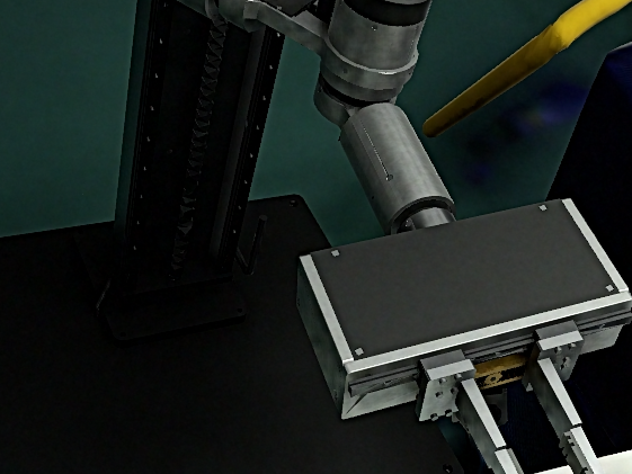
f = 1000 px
When pixel column 603, row 113 and pixel column 204, row 370 are compared by distance to the camera, the closer is pixel column 603, row 113.
The depth of pixel column 462, row 404 is 49.2 centimetres.
Measured from the camera, pixel column 264, row 99 is 106.6 centimetres away.
Pixel column 222, row 269 appears at a camera distance of 124.6 centimetres.
The depth of pixel column 107, row 423 is 113.3 centimetres.
In this image, the depth of pixel column 288, row 470 is roughly 113.7 centimetres.
